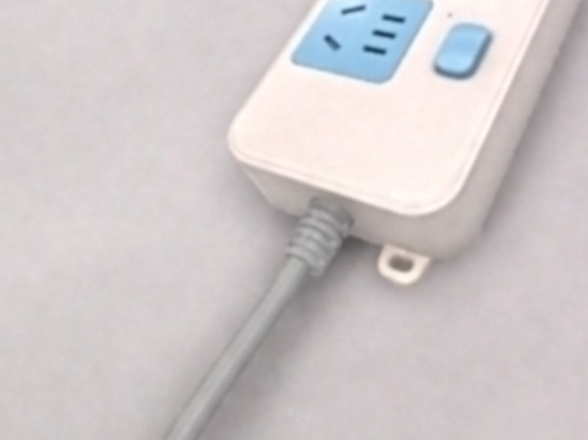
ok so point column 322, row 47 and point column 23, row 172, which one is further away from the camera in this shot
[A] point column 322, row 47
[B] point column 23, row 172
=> B
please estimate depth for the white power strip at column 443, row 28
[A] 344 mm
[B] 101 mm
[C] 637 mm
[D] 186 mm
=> D
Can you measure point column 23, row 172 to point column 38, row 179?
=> 9 mm.
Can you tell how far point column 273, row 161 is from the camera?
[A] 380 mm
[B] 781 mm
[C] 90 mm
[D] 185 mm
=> D
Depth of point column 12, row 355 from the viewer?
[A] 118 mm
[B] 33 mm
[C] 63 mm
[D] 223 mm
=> D
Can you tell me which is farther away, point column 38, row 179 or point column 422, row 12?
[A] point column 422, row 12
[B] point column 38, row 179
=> B
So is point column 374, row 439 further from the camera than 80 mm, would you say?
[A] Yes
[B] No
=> A
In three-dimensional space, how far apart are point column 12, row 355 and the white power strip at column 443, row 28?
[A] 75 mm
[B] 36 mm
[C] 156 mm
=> C
